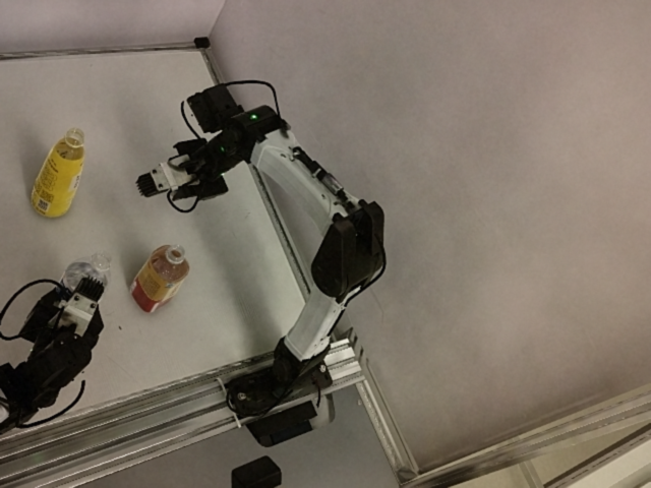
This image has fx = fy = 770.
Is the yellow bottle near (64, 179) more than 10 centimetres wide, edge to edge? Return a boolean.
False
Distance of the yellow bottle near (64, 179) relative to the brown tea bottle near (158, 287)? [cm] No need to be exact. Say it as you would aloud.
Twenty-four centimetres.
